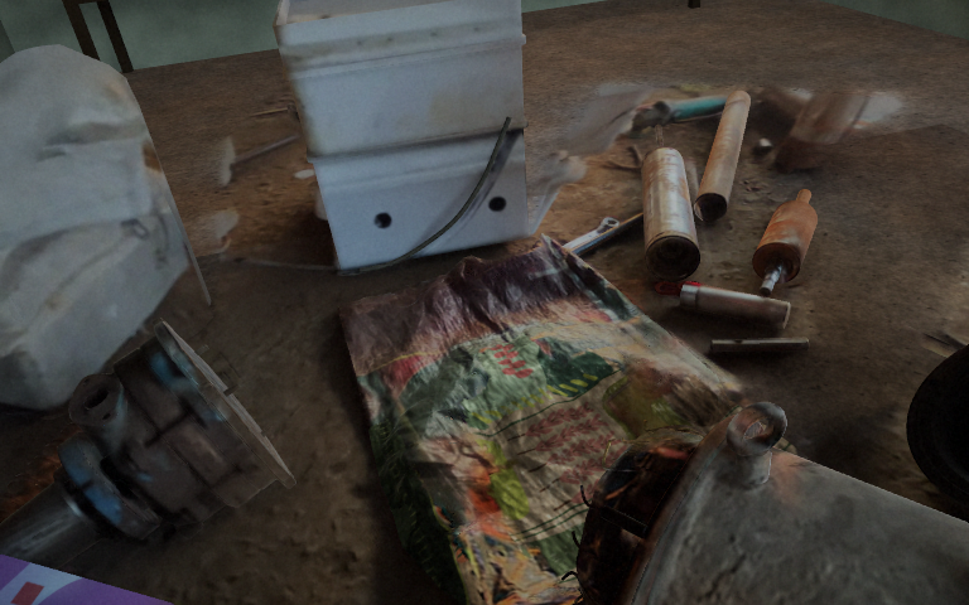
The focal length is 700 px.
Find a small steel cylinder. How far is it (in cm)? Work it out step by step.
Pixel: (692, 298)
Opposite edges: (655, 286), (788, 316)
Size in pixels = sqrt((788 - 655)^2 + (316 - 286)^2) = 136 px
Actual size ≈ 23.7 cm
Distance = focal length * actual size / size in pixels = 700 * 23.7 / 136 = 122.0 cm
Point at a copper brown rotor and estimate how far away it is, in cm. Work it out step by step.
Pixel: (787, 255)
Opposite edges: (764, 233), (805, 253)
Size in pixels = sqrt((805 - 764)^2 + (253 - 233)^2) = 46 px
Actual size ≈ 7.7 cm
Distance = focal length * actual size / size in pixels = 700 * 7.7 / 46 = 117.2 cm
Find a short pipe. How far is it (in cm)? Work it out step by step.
Pixel: (799, 342)
Opposite edges: (710, 346), (808, 343)
Size in pixels = sqrt((808 - 710)^2 + (346 - 343)^2) = 98 px
Actual size ≈ 14.5 cm
Distance = focal length * actual size / size in pixels = 700 * 14.5 / 98 = 103.6 cm
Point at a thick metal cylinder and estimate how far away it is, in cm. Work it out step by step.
Pixel: (679, 237)
Opposite edges: (643, 204), (690, 202)
Size in pixels = sqrt((690 - 643)^2 + (204 - 202)^2) = 47 px
Actual size ≈ 8.9 cm
Distance = focal length * actual size / size in pixels = 700 * 8.9 / 47 = 132.6 cm
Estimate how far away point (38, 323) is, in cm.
109.8
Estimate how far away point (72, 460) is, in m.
0.81
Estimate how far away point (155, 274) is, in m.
1.21
